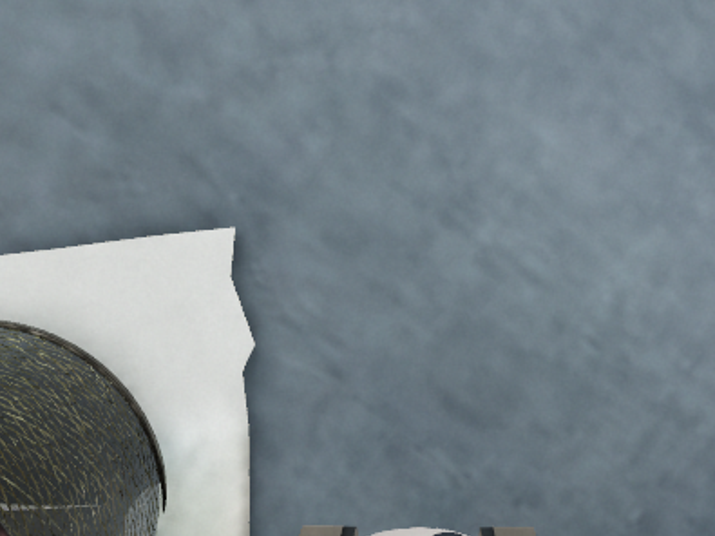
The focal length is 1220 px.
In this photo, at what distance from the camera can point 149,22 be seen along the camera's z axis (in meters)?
0.274

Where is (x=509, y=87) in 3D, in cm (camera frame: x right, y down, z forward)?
(3.4, -4.0, 27.1)

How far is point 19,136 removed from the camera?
0.915ft

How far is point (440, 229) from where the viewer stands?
276 mm

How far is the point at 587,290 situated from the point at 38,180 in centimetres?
12.6

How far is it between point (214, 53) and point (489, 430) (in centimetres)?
10.5

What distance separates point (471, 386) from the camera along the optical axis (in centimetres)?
28.0

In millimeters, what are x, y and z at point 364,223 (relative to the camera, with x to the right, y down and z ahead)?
(2, -10, 277)

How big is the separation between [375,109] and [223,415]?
7.7 cm

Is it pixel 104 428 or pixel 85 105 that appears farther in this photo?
pixel 85 105

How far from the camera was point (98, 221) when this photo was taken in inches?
11.03

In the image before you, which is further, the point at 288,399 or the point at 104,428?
the point at 288,399

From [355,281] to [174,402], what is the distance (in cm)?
5.0

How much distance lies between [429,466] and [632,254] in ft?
0.222

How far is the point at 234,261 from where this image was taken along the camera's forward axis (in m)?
0.279

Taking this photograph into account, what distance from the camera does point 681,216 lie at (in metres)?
0.272

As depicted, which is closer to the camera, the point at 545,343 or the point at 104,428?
the point at 104,428

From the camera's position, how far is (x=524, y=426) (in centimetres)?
28.0

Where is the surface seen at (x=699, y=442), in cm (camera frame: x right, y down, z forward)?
(8.0, 4.1, 27.8)

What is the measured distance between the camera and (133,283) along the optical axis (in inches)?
10.95

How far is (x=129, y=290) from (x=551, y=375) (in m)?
0.098
